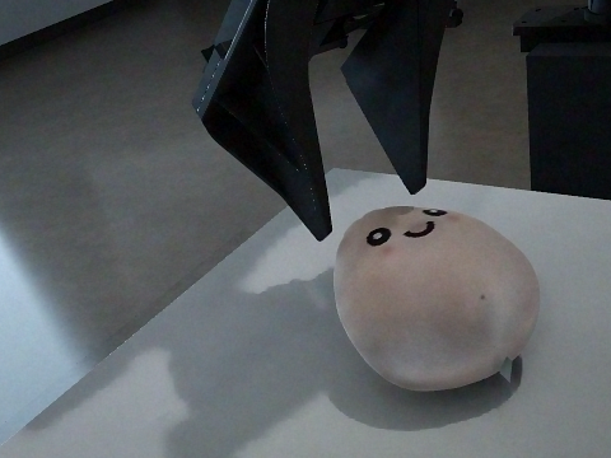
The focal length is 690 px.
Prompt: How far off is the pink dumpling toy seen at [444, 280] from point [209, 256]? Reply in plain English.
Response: The direct distance between point [209, 256] and the pink dumpling toy seen at [444, 280] works out to 168.8 cm.

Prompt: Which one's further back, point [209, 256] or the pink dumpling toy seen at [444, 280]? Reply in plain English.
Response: Of point [209, 256] and the pink dumpling toy seen at [444, 280], the camera is farther from point [209, 256].

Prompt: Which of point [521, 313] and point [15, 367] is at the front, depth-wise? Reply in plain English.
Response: Between point [521, 313] and point [15, 367], the one closer to the camera is point [521, 313].

